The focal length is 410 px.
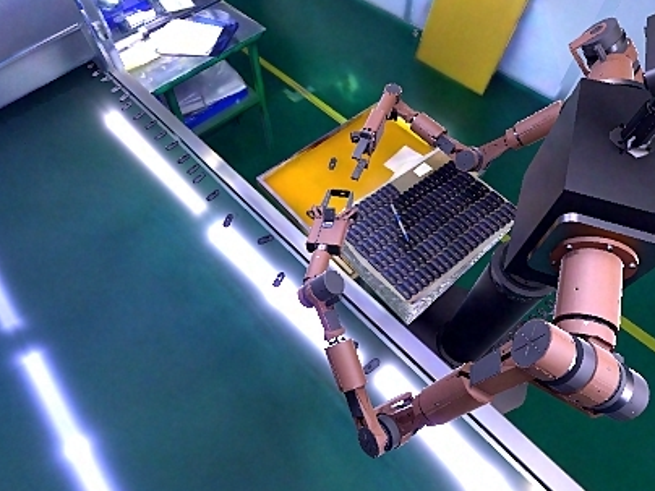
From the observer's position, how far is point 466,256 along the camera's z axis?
122.5cm

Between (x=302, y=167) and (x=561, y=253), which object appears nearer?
(x=561, y=253)

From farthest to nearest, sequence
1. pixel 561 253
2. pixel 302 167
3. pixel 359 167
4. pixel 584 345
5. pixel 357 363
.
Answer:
1. pixel 302 167
2. pixel 359 167
3. pixel 357 363
4. pixel 561 253
5. pixel 584 345

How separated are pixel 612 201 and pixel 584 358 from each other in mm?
239

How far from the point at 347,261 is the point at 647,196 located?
82.2 centimetres

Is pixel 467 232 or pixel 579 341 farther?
pixel 467 232

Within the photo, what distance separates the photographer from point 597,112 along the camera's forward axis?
2.332ft

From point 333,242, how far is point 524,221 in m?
0.399

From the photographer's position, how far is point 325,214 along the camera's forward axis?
989 millimetres

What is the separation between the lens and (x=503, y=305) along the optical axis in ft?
3.568

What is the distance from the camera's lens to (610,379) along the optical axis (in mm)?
543

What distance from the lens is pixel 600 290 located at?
0.601m

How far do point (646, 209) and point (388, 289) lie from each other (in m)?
0.676

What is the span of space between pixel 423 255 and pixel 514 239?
380 millimetres

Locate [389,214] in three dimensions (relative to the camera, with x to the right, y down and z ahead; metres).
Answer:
(0.196, -0.096, 1.291)

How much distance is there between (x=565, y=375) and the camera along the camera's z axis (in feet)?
1.822

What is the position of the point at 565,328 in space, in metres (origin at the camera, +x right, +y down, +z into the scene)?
(0.341, 0.118, 0.599)

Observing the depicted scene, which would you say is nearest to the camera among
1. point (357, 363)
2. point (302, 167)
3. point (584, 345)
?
point (584, 345)

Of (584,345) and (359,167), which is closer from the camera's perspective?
(584,345)

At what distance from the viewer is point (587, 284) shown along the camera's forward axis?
0.611 metres

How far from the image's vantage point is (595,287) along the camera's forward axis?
23.81 inches

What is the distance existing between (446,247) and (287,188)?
59.9cm

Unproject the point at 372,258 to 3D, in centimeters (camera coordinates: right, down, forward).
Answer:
(13.2, 3.7, 120.9)
